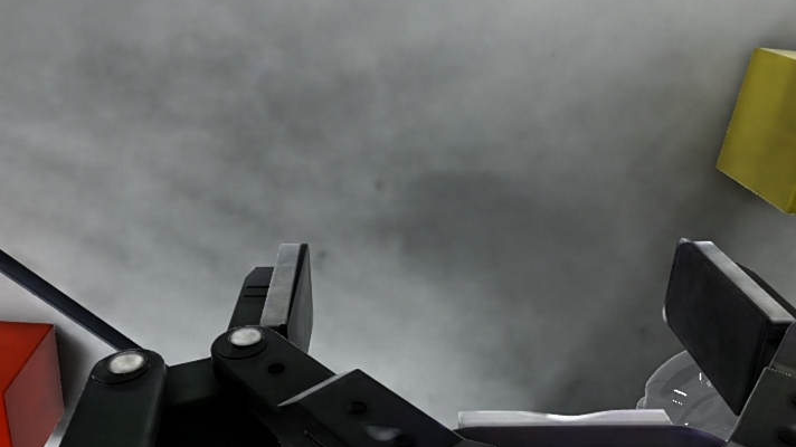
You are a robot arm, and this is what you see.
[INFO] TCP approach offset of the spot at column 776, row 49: 4.3 in
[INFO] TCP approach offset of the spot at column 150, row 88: 4.1 in
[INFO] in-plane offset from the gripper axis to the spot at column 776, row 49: 5.0 in right; 1.3 in up
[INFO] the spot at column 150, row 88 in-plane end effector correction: 4.4 in left; 0.8 in up
